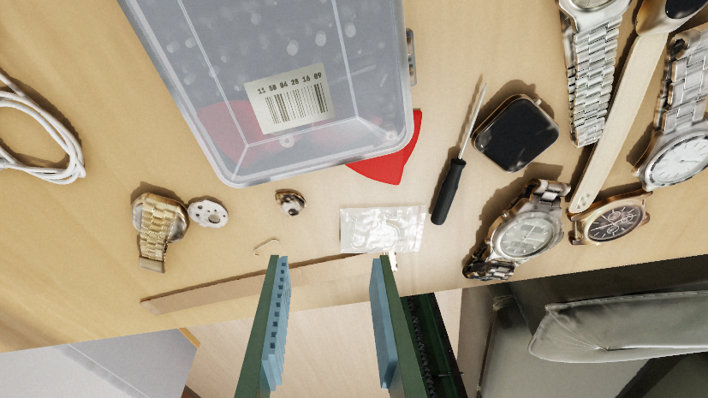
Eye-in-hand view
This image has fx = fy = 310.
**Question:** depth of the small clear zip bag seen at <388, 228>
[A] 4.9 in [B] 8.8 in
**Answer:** [B] 8.8 in

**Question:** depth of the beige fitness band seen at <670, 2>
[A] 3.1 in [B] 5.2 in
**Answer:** [B] 5.2 in

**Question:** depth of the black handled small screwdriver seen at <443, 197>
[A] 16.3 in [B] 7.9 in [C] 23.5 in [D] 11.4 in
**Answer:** [B] 7.9 in

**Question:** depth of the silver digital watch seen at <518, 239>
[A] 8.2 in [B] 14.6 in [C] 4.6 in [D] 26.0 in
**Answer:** [A] 8.2 in

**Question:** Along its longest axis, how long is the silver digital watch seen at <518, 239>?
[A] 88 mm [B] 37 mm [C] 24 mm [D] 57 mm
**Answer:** [A] 88 mm

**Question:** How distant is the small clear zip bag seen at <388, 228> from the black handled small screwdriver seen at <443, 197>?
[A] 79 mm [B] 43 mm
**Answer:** [B] 43 mm

